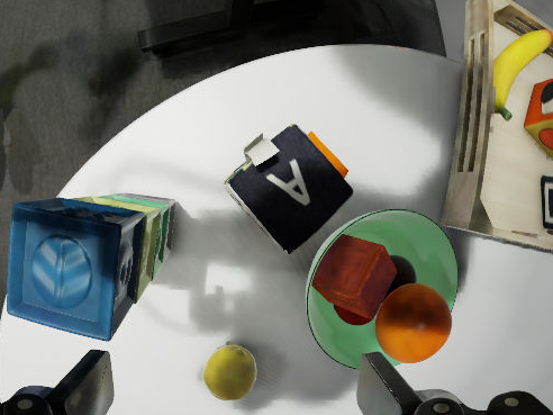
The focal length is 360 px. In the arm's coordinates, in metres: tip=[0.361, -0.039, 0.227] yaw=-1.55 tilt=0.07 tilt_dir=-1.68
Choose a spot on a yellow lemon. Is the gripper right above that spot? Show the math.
Yellow lemon: pixel (220, 378)
Where the gripper would land: (221, 248)
Offset right in the picture ≈ -0.002 m
Offset up in the picture ≈ -0.120 m
Picture right, in the arm's axes = (cos(yaw), sin(yaw)) = (cos(-1.55), sin(-1.55)) = (0.021, -1.000)
Picture up, in the arm's axes = (-sin(yaw), cos(yaw)) = (1.000, 0.021)
Move = offset right * picture right + offset up * picture up = -0.002 * (0.021, -1.000) + (-0.120) * (1.000, 0.021) = (-0.120, -0.001) m
New position = tip + move = (0.361, -0.039) + (-0.120, -0.001) = (0.241, -0.040) m
Length of the move = sqrt((-0.120)^2 + (-0.001)^2) = 0.120 m
Lined up (within 0.02 m)? 0.120 >= 0.02, so no
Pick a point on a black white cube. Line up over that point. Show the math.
Black white cube: pixel (274, 181)
Where the gripper would land: (221, 248)
Offset right in the picture ≈ 0.040 m
Offset up in the picture ≈ 0.068 m
Picture right, in the arm's axes = (cos(yaw), sin(yaw)) = (cos(-1.55), sin(-1.55)) = (0.021, -1.000)
Picture up, in the arm's axes = (-sin(yaw), cos(yaw)) = (1.000, 0.021)
Move = offset right * picture right + offset up * picture up = 0.040 * (0.021, -1.000) + 0.068 * (1.000, 0.021) = (0.069, -0.039) m
New position = tip + move = (0.361, -0.039) + (0.069, -0.039) = (0.430, -0.078) m
Length of the move = sqrt(0.069^2 + (-0.039)^2) = 0.079 m
Lined up to begin with (within 0.02 m)? 0.079 >= 0.02, so no
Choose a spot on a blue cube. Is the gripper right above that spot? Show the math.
Blue cube: pixel (78, 250)
Where the gripper would land: (221, 248)
Offset right in the picture ≈ -0.066 m
Offset up in the picture ≈ 0.038 m
Picture right, in the arm's axes = (cos(yaw), sin(yaw)) = (cos(-1.55), sin(-1.55)) = (0.021, -1.000)
Picture up, in the arm's axes = (-sin(yaw), cos(yaw)) = (1.000, 0.021)
Move = offset right * picture right + offset up * picture up = -0.066 * (0.021, -1.000) + 0.038 * (1.000, 0.021) = (0.037, 0.067) m
New position = tip + move = (0.361, -0.039) + (0.037, 0.067) = (0.398, 0.028) m
Length of the move = sqrt(0.037^2 + 0.067^2) = 0.077 m
Lined up (within 0.02 m)? 0.077 >= 0.02, so no
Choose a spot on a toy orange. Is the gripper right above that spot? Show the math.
Toy orange: pixel (410, 332)
Where the gripper would land: (221, 248)
Offset right in the picture ≈ 0.149 m
Offset up in the picture ≈ -0.055 m
Picture right, in the arm's axes = (cos(yaw), sin(yaw)) = (cos(-1.55), sin(-1.55)) = (0.021, -1.000)
Picture up, in the arm's axes = (-sin(yaw), cos(yaw)) = (1.000, 0.021)
Move = offset right * picture right + offset up * picture up = 0.149 * (0.021, -1.000) + (-0.055) * (1.000, 0.021) = (-0.052, -0.150) m
New position = tip + move = (0.361, -0.039) + (-0.052, -0.150) = (0.309, -0.189) m
Length of the move = sqrt((-0.052)^2 + (-0.150)^2) = 0.159 m
Lined up (within 0.02 m)? 0.159 >= 0.02, so no
